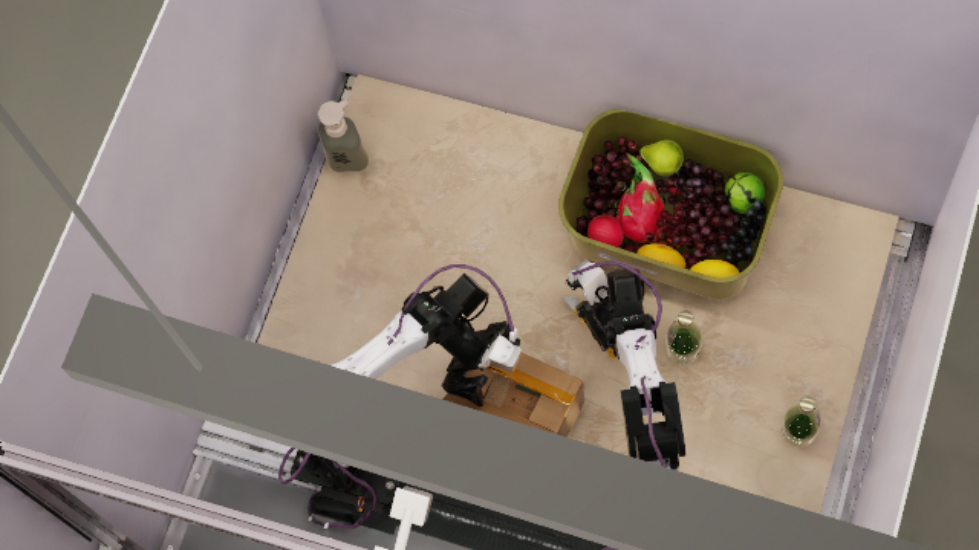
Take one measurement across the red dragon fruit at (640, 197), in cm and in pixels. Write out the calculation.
Physical size ≈ 14.7 cm
Edges: (638, 242), (643, 165)
Size in pixels = sqrt((643 - 638)^2 + (242 - 165)^2) = 77 px
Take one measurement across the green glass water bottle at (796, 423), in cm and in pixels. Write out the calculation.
Physical size ≈ 6.5 cm
Edges: (783, 419), (818, 431)
Size in pixels = sqrt((818 - 783)^2 + (431 - 419)^2) = 37 px
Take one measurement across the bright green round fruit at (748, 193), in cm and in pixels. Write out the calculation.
Physical size ≈ 7.3 cm
Edges: (725, 193), (764, 193)
Size in pixels = 764 - 725 = 39 px
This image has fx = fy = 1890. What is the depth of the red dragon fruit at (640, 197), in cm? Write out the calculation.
Distance from the camera = focal length * physical size / size in pixels = 1890 * 14.7 / 77 = 360.8 cm
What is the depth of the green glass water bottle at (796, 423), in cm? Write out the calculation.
Distance from the camera = focal length * physical size / size in pixels = 1890 * 6.5 / 37 = 332.0 cm
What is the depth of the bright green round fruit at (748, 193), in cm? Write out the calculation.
Distance from the camera = focal length * physical size / size in pixels = 1890 * 7.3 / 39 = 353.8 cm
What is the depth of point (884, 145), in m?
3.336
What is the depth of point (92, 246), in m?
2.785
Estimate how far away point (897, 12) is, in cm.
288.1
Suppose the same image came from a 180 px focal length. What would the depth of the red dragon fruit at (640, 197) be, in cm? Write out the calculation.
Distance from the camera = focal length * physical size / size in pixels = 180 * 14.7 / 77 = 34.4 cm
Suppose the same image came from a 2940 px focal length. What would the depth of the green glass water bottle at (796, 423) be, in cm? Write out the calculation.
Distance from the camera = focal length * physical size / size in pixels = 2940 * 6.5 / 37 = 516.5 cm
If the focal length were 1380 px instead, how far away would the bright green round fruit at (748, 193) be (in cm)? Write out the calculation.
Distance from the camera = focal length * physical size / size in pixels = 1380 * 7.3 / 39 = 258.3 cm
